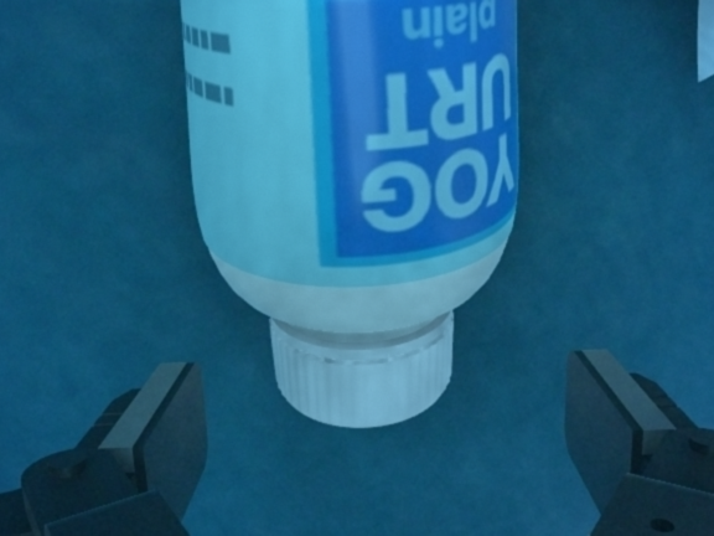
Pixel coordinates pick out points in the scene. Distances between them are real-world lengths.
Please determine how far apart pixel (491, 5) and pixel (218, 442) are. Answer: 146 millimeters.
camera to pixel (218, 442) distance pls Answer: 217 millimeters.
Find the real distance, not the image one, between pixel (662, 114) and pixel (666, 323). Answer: 63 millimeters.
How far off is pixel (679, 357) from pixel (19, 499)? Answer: 186 millimeters.
